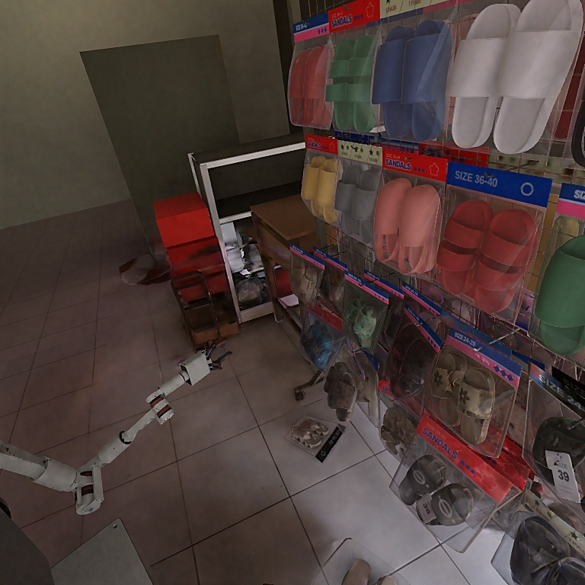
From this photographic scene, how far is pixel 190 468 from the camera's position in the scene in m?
1.72

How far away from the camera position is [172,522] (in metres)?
1.52

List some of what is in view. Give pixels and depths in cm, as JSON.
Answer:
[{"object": "pink sandal packet", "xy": [411, 185], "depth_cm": 89.2}]

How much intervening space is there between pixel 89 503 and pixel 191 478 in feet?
1.91

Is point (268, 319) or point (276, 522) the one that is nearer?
point (276, 522)

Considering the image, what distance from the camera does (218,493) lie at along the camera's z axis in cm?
160.0

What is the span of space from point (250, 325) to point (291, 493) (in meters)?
1.26

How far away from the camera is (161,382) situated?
7.389 feet

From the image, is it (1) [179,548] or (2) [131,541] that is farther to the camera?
(1) [179,548]

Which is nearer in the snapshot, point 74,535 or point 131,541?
point 131,541

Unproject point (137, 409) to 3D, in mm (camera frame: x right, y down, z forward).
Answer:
(-851, 642, 2085)

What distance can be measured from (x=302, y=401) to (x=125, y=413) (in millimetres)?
969

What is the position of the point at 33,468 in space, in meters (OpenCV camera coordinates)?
(-0.703, 0.477, 1.032)

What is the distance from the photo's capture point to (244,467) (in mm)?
1689

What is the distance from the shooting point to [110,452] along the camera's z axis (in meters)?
1.21

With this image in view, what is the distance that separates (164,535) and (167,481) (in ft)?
0.78

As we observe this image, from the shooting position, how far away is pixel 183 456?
5.842ft

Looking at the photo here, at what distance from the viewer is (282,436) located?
180.4 cm
